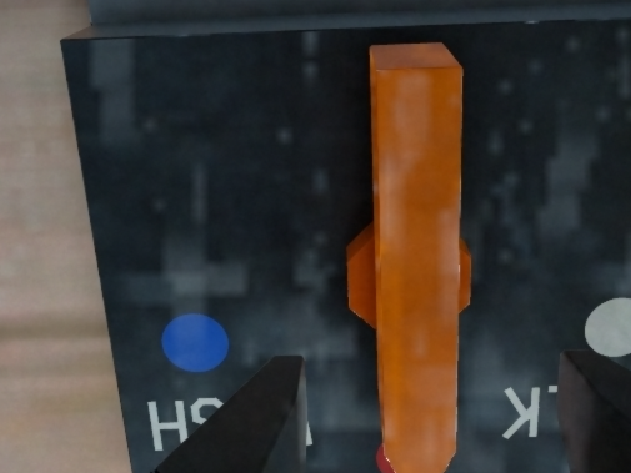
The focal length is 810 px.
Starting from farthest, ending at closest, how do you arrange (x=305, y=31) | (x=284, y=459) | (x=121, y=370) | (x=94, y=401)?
(x=94, y=401) > (x=121, y=370) > (x=305, y=31) > (x=284, y=459)

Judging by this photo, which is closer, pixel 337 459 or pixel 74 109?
pixel 74 109

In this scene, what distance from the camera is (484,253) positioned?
0.15 meters

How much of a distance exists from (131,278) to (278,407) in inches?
2.77

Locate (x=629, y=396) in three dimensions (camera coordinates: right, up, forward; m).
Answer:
(0.036, -0.018, 0.091)

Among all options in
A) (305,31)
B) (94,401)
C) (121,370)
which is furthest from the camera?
(94,401)

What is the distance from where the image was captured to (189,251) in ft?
0.50

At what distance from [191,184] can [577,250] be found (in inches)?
2.86

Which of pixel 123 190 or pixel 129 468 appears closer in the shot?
pixel 123 190

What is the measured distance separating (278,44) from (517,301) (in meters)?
0.07

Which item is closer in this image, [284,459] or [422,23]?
[284,459]

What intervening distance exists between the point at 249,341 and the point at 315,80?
0.173 ft

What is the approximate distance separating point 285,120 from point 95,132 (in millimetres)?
34

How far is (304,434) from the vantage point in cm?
10.7

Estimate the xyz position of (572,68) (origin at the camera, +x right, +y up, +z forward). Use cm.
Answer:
(4.4, 2.9, 13.7)

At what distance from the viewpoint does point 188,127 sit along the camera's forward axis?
143 mm

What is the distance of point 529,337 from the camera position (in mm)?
157

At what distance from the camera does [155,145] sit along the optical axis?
0.473ft

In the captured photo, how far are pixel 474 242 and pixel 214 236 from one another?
0.05 metres

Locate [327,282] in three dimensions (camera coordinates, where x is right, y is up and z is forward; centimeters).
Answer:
(0.2, -0.9, 15.3)

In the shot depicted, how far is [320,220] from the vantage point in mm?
149

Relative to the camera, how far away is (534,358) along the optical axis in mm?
158

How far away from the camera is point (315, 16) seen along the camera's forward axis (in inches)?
6.01
